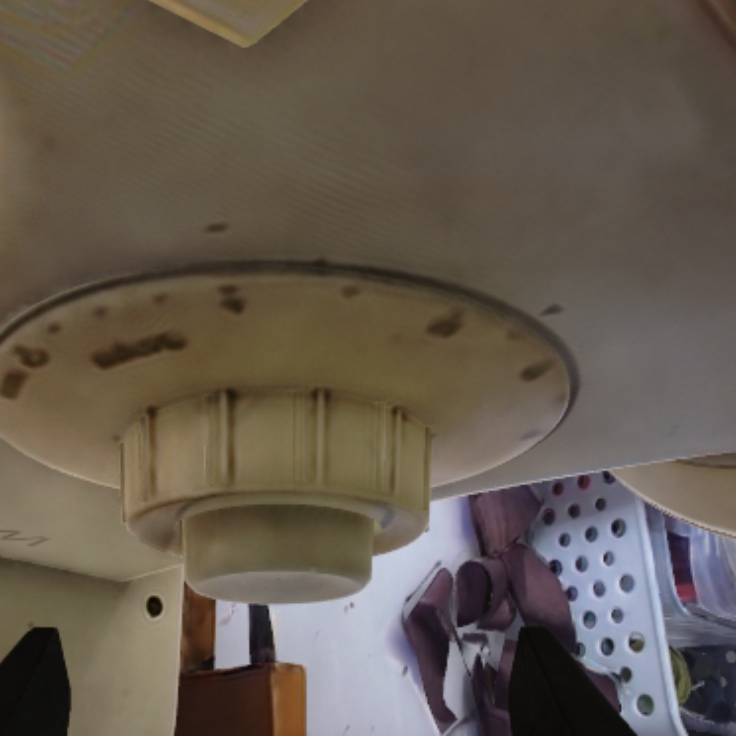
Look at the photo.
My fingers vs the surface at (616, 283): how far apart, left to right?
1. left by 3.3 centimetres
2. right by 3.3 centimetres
2.
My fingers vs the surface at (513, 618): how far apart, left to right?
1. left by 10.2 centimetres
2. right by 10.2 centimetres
2.
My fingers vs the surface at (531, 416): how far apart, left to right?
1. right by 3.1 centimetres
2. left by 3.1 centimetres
1.
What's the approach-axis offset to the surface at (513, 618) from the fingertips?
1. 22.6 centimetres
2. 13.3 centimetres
1.
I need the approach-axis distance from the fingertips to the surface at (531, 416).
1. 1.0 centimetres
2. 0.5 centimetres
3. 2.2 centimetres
3.
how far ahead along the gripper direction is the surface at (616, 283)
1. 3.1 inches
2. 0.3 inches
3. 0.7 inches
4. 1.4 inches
2.
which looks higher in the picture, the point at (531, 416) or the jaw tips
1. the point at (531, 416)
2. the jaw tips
1.
